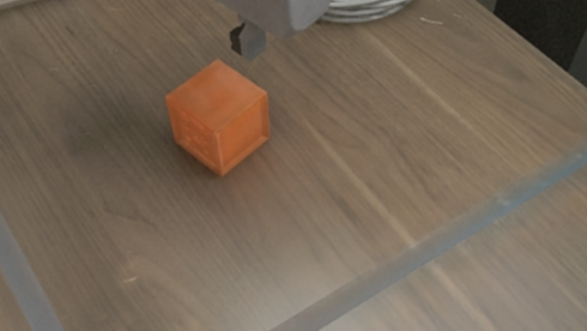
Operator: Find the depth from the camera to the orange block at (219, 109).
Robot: around 50.8 cm
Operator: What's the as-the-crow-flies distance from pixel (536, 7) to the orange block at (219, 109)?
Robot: around 57.7 cm
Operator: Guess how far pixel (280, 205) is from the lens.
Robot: around 52.0 cm
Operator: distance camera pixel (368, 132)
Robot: around 56.3 cm
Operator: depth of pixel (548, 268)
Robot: around 48.6 cm
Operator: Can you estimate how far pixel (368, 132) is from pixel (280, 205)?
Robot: around 9.9 cm
